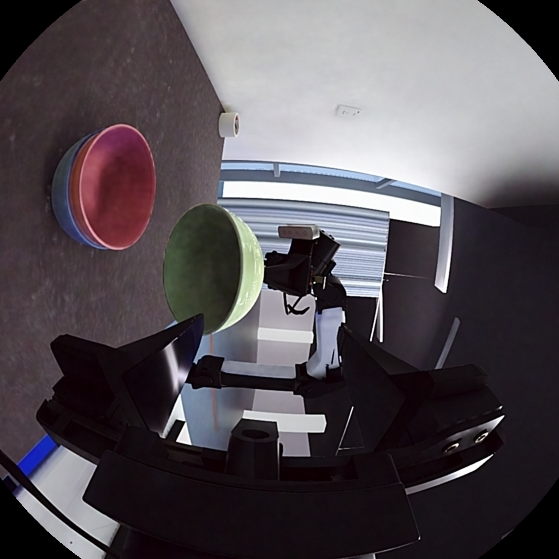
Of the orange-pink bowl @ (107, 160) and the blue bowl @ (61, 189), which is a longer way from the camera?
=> the orange-pink bowl
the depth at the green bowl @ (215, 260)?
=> 320 mm
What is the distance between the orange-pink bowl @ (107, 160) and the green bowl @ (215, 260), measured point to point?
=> 214 mm
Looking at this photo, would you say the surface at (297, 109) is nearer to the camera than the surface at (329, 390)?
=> no
